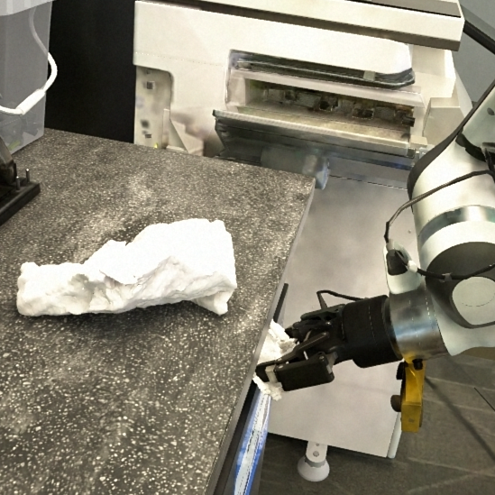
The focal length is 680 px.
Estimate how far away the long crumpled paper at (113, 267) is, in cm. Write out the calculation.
Real size ≈ 19.4 cm
Endpoints: (20, 268), (234, 266)
Apparent size = √((234 - 20)² + (268 - 266)²) = 214 px
Depth = focal length · real size / apparent size = 680 · 19.4 / 214 = 61.6 cm
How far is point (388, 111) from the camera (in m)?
1.312
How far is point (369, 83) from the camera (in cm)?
126.6
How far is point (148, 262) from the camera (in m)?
0.584
